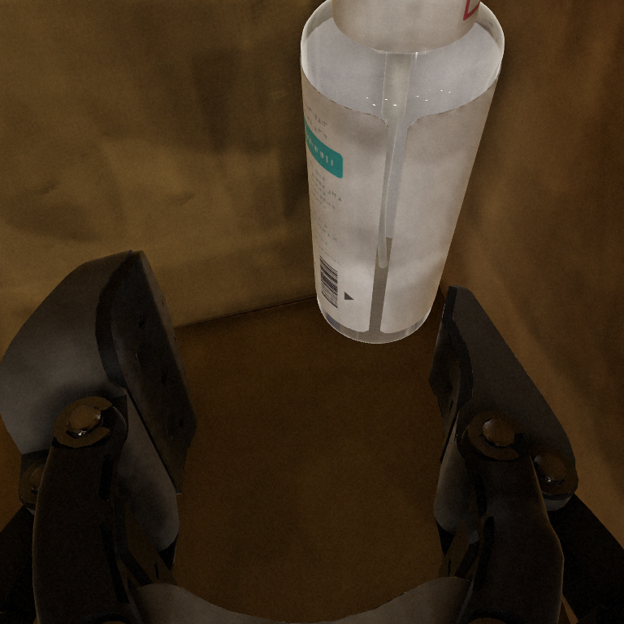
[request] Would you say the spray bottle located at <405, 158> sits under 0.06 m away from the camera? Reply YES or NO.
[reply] NO
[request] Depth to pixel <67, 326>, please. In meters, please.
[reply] 0.084 m
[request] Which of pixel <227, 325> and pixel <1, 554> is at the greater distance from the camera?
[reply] Pixel <227, 325>
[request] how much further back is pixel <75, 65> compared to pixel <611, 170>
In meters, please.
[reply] 0.033 m
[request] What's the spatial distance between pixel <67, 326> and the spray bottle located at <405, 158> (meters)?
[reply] 0.068 m
